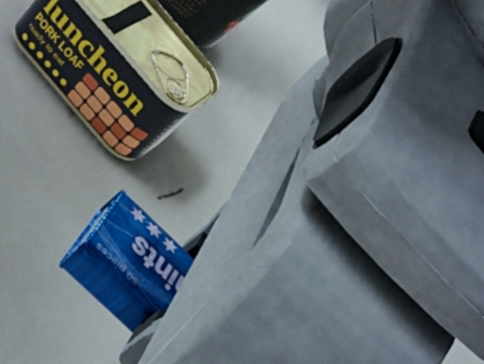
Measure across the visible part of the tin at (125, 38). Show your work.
True size: about 7.2 cm
Edge pixels: (60, 95), (162, 7)
Size in the image = sqrt((162 - 60)^2 + (95 - 7)^2) = 135 px
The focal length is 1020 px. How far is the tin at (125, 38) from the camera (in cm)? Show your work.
Distance = focal length * true size / size in the image = 1020 * 7.2 / 135 = 54.4 cm
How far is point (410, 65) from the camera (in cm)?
22.2
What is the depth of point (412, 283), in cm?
21.9
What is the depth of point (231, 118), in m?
0.623
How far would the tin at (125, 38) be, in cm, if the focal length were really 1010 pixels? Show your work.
Distance = focal length * true size / size in the image = 1010 * 7.2 / 135 = 53.9 cm
